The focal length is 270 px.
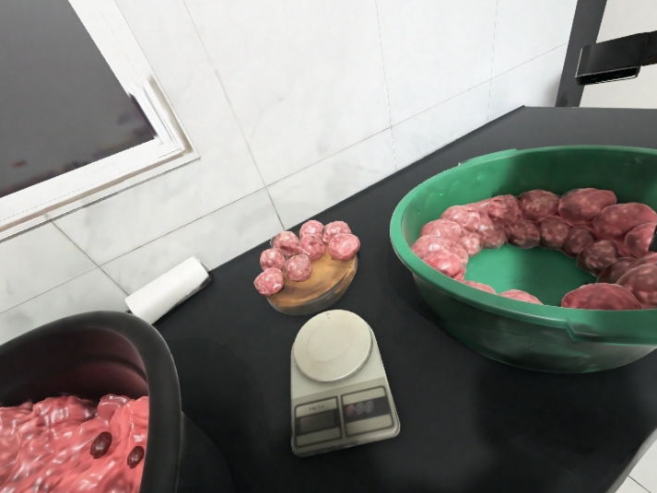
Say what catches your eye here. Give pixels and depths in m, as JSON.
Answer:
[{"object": "meatball", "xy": [269, 282], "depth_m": 0.579}, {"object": "white kitchen scale", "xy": [349, 411], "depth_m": 0.387}, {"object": "white paper towel roll", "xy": [163, 287], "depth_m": 0.681}]

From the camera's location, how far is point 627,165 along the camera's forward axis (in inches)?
18.13

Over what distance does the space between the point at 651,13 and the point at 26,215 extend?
2373 millimetres

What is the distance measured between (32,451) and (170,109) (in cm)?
63.0

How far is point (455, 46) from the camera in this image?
903 millimetres

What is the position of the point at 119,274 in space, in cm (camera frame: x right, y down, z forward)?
(-54.5, 7.3, 70.3)

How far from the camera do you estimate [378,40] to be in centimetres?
77.5

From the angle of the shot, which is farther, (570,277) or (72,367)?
(570,277)

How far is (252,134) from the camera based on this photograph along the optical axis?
0.72 metres

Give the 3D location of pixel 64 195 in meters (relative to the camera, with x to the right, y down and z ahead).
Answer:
(-0.571, -0.109, 0.586)

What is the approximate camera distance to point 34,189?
557mm

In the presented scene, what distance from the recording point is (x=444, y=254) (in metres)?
0.41

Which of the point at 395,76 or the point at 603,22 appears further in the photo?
the point at 603,22

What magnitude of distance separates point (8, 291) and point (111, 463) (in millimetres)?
571

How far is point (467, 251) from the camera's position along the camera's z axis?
57.1 cm

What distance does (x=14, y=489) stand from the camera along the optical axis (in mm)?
320

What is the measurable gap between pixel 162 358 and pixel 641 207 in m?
0.69

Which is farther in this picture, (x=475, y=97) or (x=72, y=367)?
(x=475, y=97)
